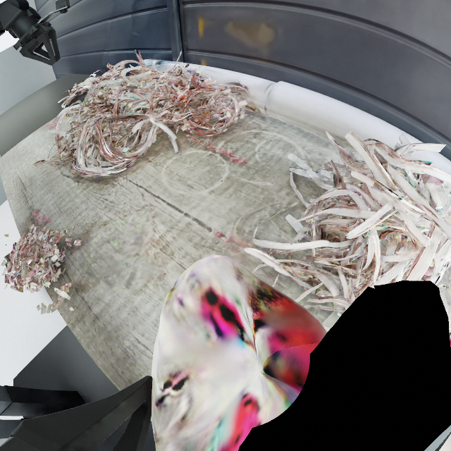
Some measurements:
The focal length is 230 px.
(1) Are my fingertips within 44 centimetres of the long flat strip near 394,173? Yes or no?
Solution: Yes.
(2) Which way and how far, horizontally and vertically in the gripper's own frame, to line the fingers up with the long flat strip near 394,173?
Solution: 14.3 centimetres to the right, 12.5 centimetres up.
